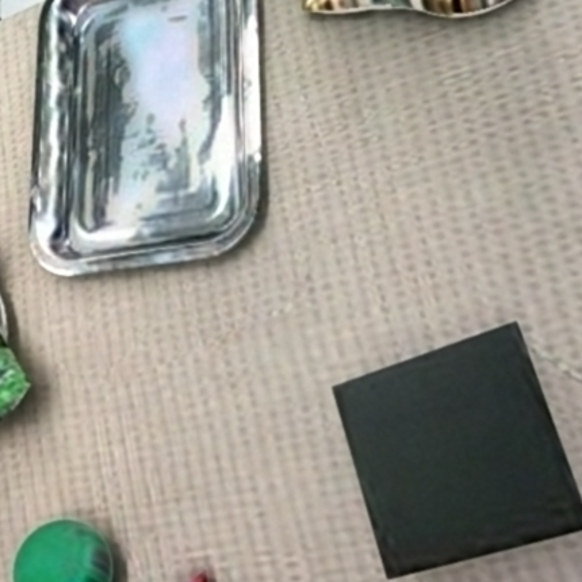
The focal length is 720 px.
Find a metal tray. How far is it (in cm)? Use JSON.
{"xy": [107, 90], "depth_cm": 59.0}
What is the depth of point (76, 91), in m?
0.602
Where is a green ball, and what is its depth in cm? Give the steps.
Position in the image: (81, 569)
Edge pixels: (12, 571), (112, 571)
Size in the image = 112 - 12 = 100 px
Physical size ≈ 6.5 cm
Distance = focal length · physical size / size in the image = 720 · 6.5 / 100 = 46.8 cm
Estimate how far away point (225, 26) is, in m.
0.565
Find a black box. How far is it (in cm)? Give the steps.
Position in the image: (463, 470)
Edge pixels: (423, 354), (490, 554)
Size in the image = √((490 - 423)² + (554 - 354)²) = 211 px
Physical size ≈ 10.1 cm
Distance = focal length · physical size / size in the image = 720 · 10.1 / 211 = 34.5 cm
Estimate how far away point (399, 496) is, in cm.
36.0
